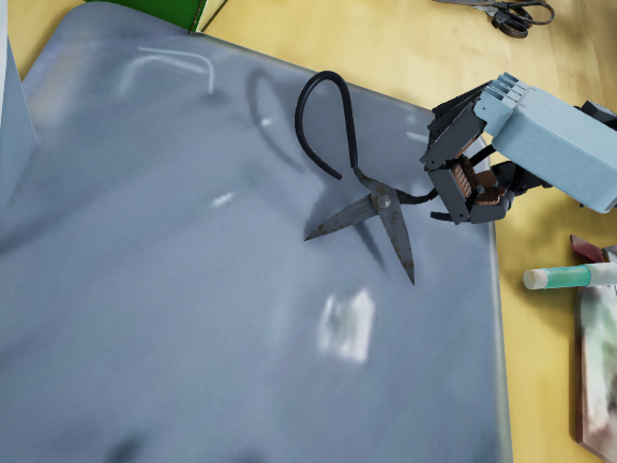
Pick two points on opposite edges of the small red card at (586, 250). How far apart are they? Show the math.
Real span ≈ 3.8 cm
Endpoints: (571, 242), (604, 259)
Span in pixels = √((604 - 571)² + (259 - 242)²) = 37 px
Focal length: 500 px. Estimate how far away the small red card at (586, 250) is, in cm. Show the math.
Distance = focal length · real span / span in pixels = 500 · 3.8 / 37 = 51.4 cm
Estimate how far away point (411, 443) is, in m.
0.372
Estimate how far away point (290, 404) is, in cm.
35.6
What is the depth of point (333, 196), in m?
0.447
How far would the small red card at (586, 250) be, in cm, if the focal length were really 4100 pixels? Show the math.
Distance = focal length · real span / span in pixels = 4100 · 3.8 / 37 = 421.1 cm
